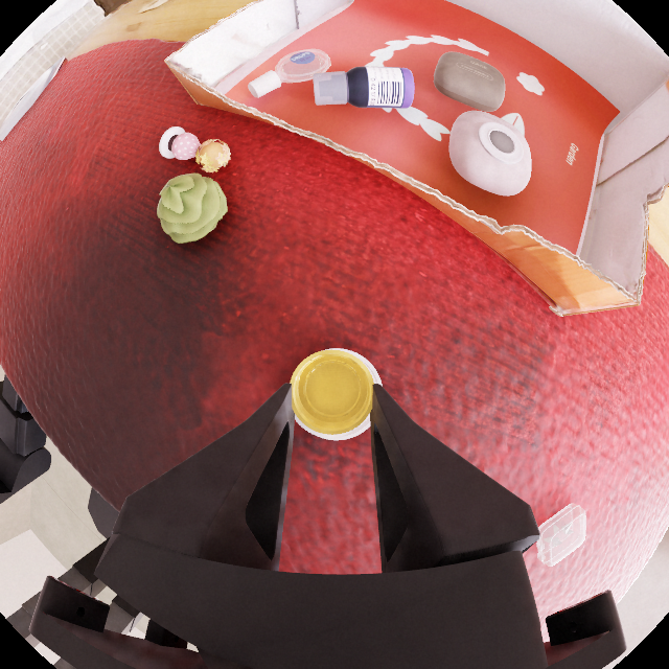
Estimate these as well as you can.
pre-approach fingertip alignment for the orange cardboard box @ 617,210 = Right by 17.8 cm; up by 8.5 cm.
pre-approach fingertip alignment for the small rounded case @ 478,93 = Right by 9.0 cm; up by 14.1 cm.
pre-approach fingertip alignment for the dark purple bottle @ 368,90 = Right by 1.8 cm; up by 12.9 cm.
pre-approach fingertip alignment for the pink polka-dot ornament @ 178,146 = Left by 9.3 cm; up by 10.3 cm.
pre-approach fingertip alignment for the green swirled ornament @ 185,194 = Left by 7.1 cm; up by 7.4 cm.
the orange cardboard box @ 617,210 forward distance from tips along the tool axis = 5.8 cm.
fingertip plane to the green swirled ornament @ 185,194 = 5.2 cm.
